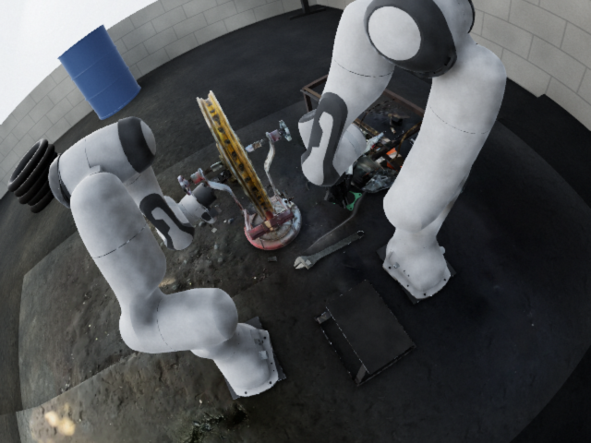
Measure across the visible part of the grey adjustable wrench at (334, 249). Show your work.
Actual size ≈ 21.9 cm
Opposite edges: (294, 267), (358, 239)
Apparent size = √((358 - 294)² + (267 - 239)²) = 70 px
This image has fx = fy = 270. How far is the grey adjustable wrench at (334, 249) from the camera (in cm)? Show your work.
Distance from the camera = focal length · actual size / apparent size = 270 · 21.9 / 70 = 84.5 cm
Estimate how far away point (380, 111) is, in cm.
125.1
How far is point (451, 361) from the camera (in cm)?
57.8
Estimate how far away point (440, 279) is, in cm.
67.5
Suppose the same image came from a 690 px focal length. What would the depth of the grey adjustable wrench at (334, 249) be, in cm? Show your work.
Distance from the camera = focal length · actual size / apparent size = 690 · 21.9 / 70 = 215.9 cm
